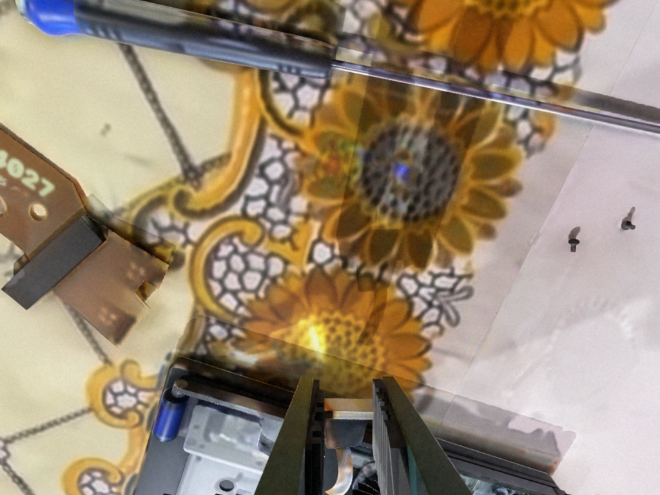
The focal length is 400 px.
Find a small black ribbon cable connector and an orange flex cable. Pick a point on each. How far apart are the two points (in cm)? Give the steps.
Small black ribbon cable connector: pixel (345, 434), depth ≈ 13.5 cm
Orange flex cable: pixel (112, 282), depth ≈ 15.2 cm
Difference across the image ≈ 10.2 cm
Depth difference = 15.2 − 13.5 = 1.7 cm
Total distance = √(difference across the image² + depth difference²) = √(10.2² + 1.7²) = 10.3 cm
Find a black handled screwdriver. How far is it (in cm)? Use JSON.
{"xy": [239, 40], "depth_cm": 12.3}
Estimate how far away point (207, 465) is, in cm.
16.5
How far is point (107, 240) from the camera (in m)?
0.15
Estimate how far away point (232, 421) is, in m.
0.15
